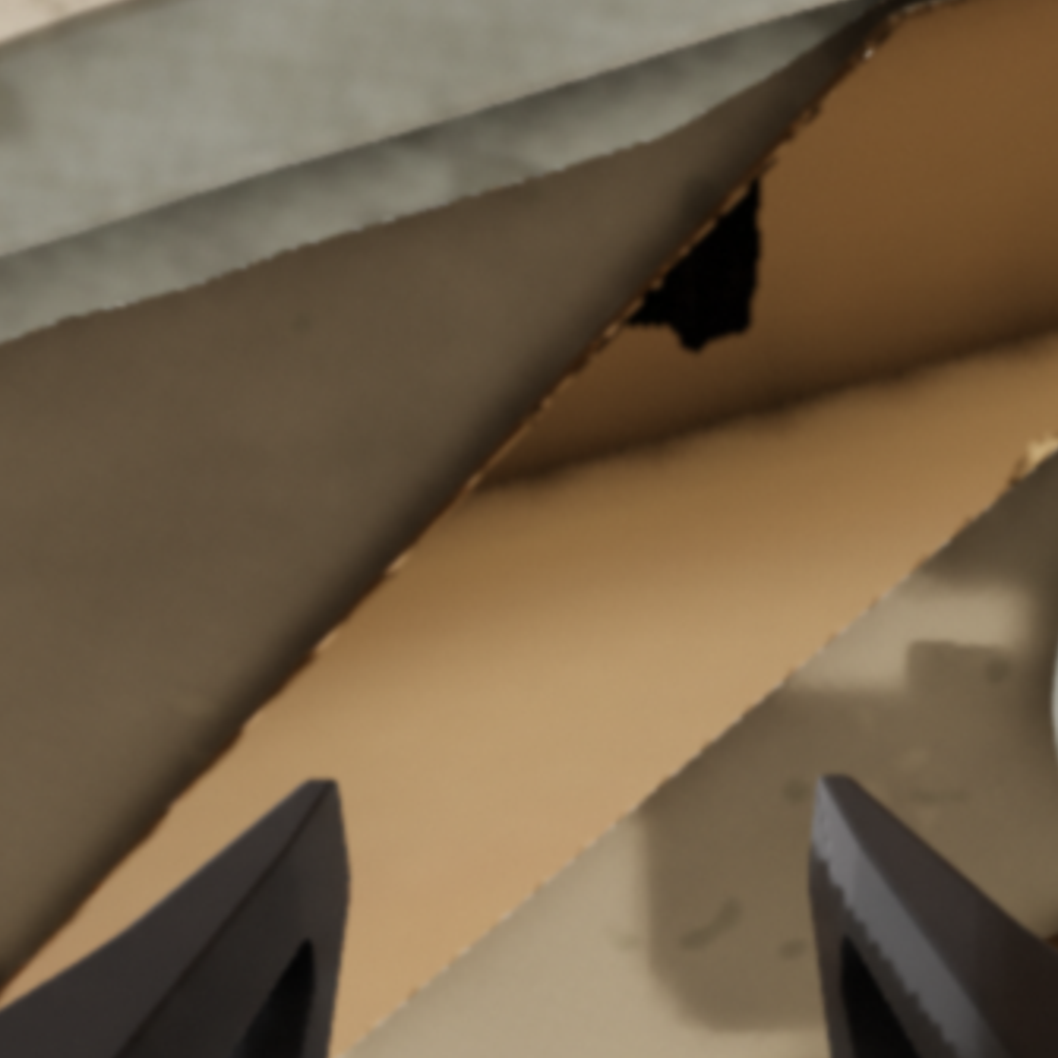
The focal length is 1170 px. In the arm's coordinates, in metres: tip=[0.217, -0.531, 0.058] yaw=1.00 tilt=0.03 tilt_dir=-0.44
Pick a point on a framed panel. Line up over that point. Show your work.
Framed panel: pixel (288, 191)
Where the gripper would land: (580, 492)
Error right in the image ≈ -0.038 m
Error up in the image ≈ 0.044 m
Image right, in the arm's axes = (cos(yaw), sin(yaw)) = (cos(1.00), sin(1.00)) = (0.540, 0.841)
Image up, in the arm's axes = (-sin(yaw), cos(yaw)) = (-0.841, 0.540)
Move = error right · image right + error up · image up = -0.038 · (0.540, 0.841) + 0.044 · (-0.841, 0.540) = (-0.058, -0.008) m
Target = tip + move = (0.217, -0.531) + (-0.058, -0.008) = (0.159, -0.539) m
Length of the move = √((-0.058)² + (-0.008)²) = 0.059 m
Lined up before moving (within 0.02 m)? 0.059 ≥ 0.02, so no
